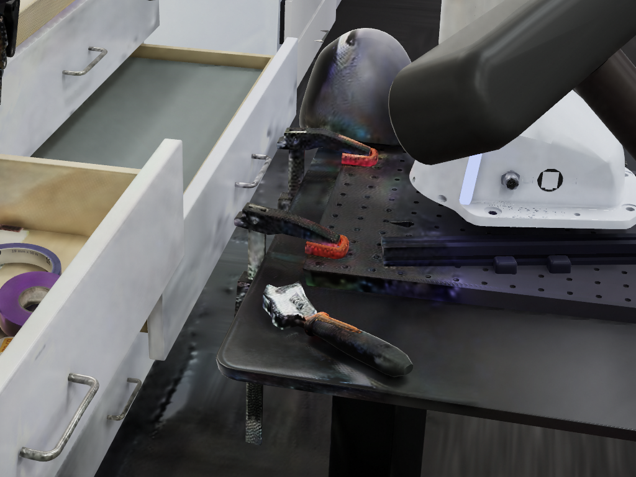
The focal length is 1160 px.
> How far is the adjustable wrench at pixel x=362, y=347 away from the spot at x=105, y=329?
roughly 9.1 in
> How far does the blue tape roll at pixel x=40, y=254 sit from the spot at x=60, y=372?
roughly 10.1 in
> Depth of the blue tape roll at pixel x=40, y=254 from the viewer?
roughly 44.7 in
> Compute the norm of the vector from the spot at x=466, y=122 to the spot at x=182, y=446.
roughly 70.1 in
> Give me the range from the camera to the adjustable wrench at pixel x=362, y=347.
roughly 36.8 in
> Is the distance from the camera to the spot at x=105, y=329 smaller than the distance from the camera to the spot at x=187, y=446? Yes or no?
yes
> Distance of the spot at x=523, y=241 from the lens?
roughly 42.6 in
